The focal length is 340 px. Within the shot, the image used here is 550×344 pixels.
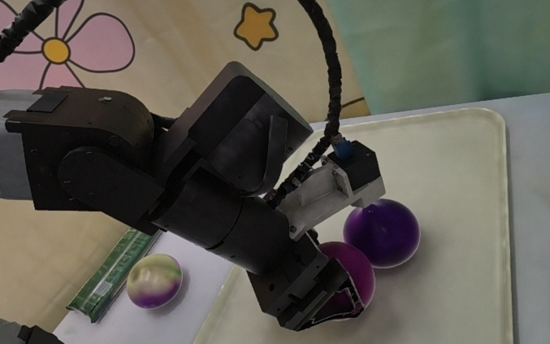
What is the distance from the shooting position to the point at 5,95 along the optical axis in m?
0.188

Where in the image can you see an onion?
[149, 277]

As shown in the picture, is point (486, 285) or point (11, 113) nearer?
point (11, 113)

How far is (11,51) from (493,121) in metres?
0.509

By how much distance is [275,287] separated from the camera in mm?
263

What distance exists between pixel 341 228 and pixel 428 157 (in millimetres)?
150

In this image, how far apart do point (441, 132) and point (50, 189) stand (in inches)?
18.52

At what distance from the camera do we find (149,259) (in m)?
0.481

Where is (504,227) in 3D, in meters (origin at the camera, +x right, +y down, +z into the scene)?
(0.212, 0.050, 0.341)

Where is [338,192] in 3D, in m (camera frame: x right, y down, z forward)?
(0.051, 0.016, 0.287)

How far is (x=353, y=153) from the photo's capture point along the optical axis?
10.97 inches

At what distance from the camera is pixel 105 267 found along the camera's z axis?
592 millimetres

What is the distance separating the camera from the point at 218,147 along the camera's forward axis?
8.33 inches

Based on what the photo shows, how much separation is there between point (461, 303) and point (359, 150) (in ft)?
0.555

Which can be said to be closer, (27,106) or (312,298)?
(27,106)

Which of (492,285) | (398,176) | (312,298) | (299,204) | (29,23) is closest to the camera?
(29,23)

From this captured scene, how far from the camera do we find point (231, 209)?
239mm

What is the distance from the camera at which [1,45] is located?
0.168 metres
